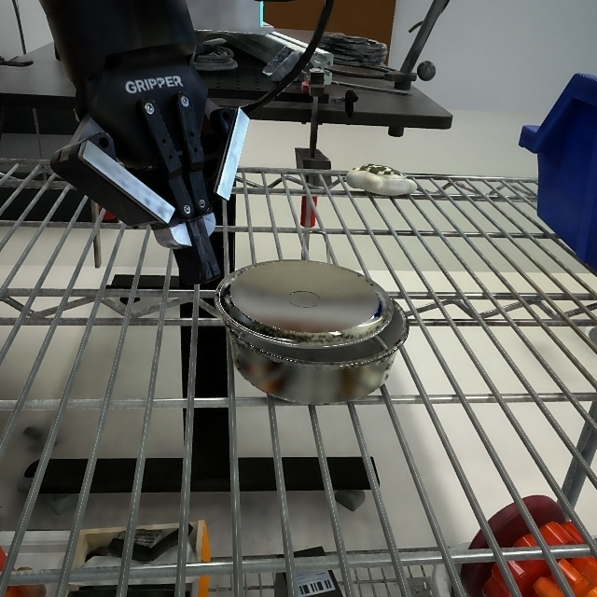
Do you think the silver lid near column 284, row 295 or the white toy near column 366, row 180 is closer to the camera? The silver lid
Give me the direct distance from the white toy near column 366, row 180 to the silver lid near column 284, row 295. 277 mm
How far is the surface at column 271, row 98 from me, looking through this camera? 401 mm
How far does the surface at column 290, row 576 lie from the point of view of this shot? 230 mm
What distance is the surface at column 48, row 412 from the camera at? 1385 mm
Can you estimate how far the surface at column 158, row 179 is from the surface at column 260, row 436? 1075 mm
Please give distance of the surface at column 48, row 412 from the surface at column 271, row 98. 1178 mm
